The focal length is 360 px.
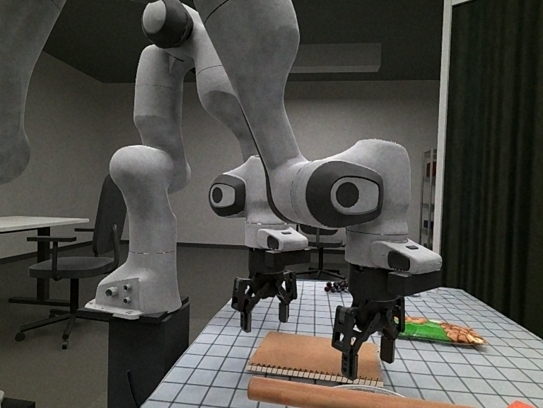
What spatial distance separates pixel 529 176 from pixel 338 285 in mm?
745

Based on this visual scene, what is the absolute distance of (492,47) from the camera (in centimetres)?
125.0

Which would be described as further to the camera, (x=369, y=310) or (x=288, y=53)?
(x=369, y=310)

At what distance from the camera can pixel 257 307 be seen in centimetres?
91.8

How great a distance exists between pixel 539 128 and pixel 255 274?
1.10 metres

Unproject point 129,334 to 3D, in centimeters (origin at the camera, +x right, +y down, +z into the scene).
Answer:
(-32.6, 30.0, 81.8)

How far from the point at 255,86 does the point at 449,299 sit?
34.96 inches

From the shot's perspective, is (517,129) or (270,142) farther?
(517,129)

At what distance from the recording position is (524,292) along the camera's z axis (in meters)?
1.19

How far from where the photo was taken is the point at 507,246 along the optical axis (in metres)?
1.22

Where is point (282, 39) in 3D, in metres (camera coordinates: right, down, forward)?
(0.013, -0.191, 0.415)

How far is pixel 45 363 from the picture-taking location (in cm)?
202.0

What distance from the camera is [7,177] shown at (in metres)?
0.46

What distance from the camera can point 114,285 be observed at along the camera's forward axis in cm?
83.5

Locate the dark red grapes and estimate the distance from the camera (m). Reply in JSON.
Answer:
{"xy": [336, 288], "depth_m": 1.074}

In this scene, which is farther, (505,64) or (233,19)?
(505,64)

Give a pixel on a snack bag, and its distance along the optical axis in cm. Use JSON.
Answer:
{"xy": [428, 328], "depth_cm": 73.0}

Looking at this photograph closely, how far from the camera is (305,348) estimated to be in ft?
2.12

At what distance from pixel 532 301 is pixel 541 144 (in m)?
0.51
